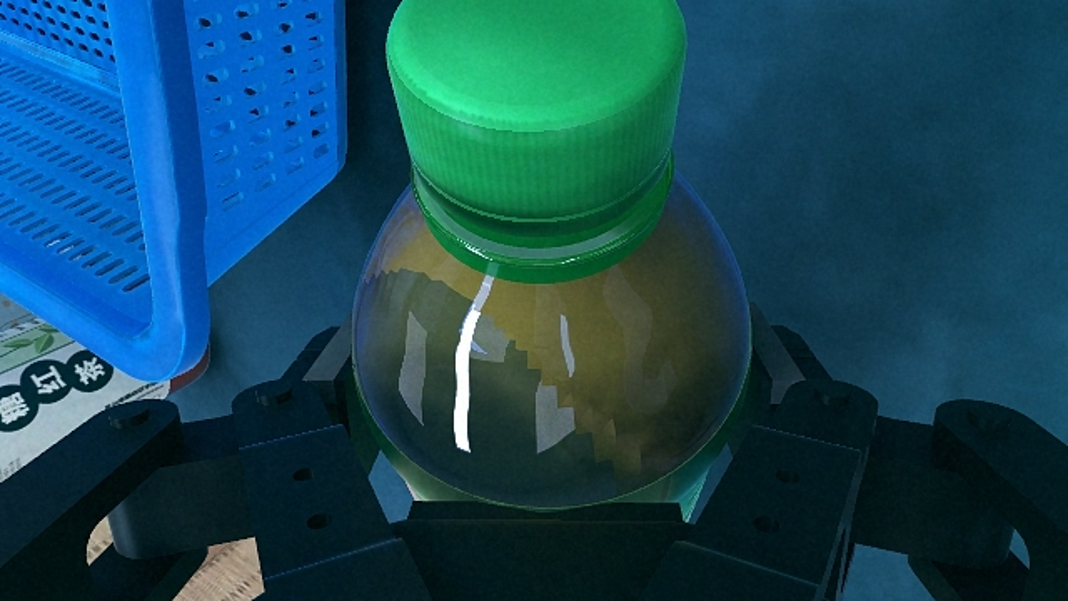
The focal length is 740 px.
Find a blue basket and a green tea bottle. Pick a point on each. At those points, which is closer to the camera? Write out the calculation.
Blue basket: pixel (154, 80), depth ≈ 17.1 cm
Green tea bottle: pixel (653, 424), depth ≈ 9.7 cm
Depths: 9.7 < 17.1
Closer to the camera: green tea bottle
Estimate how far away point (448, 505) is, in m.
0.086
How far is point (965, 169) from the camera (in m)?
0.181
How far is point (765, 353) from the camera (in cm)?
12.1
